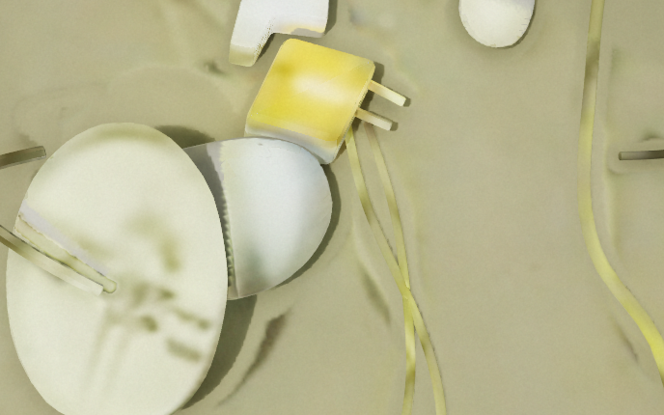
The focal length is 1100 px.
Tell me how far into the scene the cream oval disc at x=108, y=302 sits, measured from the camera. Don't use digits.
Four hundred eighty-two millimetres
Compute the depth of the yellow adapter at x=294, y=106 in camera coordinates. Don't use digits.
Five hundred sixty-one millimetres
Quick one: depth of the long yellow wire at x=585, y=152? Don't use digits.
Five hundred ninety-eight millimetres
